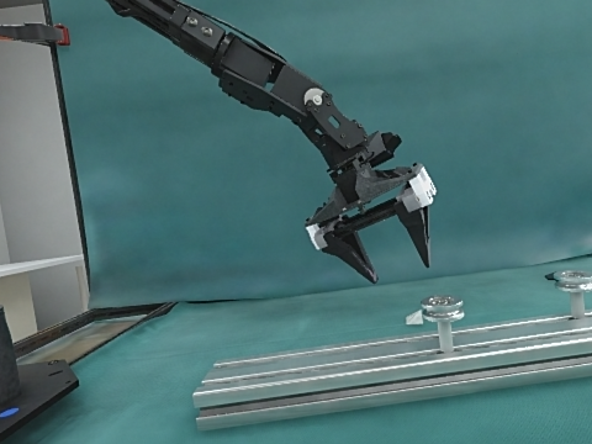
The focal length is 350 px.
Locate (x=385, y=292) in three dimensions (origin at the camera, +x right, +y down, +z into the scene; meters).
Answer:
(0.154, 0.121, 0.575)

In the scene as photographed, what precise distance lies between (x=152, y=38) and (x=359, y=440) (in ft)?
2.44

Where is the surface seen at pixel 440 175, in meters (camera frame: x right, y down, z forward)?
(0.283, -0.090, 0.645)

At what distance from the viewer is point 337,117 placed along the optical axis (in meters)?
0.36

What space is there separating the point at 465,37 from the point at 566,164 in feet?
1.03

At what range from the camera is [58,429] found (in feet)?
1.03

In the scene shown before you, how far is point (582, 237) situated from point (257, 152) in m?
0.64

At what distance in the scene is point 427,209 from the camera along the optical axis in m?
0.38

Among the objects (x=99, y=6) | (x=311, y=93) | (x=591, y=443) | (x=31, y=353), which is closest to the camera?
(x=591, y=443)

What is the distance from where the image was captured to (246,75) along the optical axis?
35.3 cm

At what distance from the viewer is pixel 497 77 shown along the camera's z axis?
0.63m

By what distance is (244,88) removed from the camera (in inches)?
14.36

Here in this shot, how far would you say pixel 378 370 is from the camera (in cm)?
25.7

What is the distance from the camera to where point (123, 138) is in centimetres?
70.3

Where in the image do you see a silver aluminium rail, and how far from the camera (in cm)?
(438, 365), 25.3 cm

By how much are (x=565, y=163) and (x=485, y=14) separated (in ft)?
1.07

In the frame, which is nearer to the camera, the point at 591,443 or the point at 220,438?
the point at 591,443

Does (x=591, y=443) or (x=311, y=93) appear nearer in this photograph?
(x=591, y=443)
